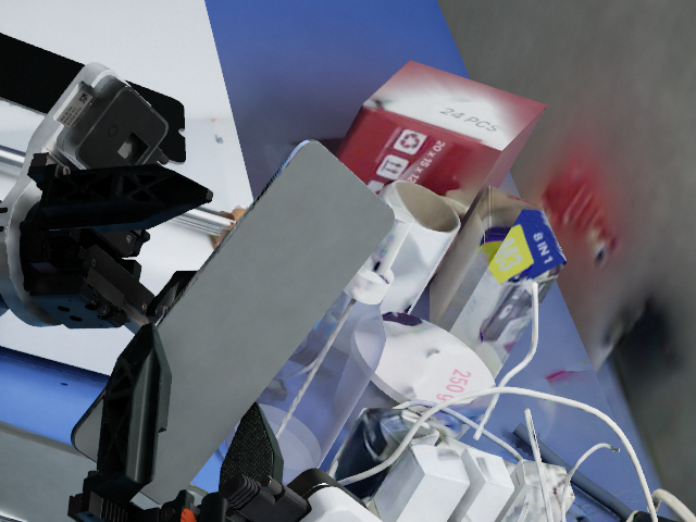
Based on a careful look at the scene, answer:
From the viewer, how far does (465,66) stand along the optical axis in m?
1.945

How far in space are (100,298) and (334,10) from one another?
84.9cm

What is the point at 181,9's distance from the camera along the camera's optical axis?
5.060 feet

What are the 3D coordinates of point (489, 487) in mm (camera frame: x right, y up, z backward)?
(75, -120, -1296)

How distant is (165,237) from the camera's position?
1309mm

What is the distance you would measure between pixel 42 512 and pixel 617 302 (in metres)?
0.536

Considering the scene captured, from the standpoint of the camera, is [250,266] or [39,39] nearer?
[250,266]

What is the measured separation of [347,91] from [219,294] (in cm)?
80.4

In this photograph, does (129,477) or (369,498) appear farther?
(369,498)

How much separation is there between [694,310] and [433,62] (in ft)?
1.424

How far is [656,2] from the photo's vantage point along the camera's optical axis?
5.544ft

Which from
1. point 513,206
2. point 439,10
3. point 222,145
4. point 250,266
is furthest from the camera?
point 439,10

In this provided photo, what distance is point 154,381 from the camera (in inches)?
37.92

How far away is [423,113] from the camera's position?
1536mm

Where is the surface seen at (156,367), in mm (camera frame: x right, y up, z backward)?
(-76, -42, -967)

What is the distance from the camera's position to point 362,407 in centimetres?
141.0

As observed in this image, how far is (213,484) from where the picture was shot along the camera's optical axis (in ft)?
4.330
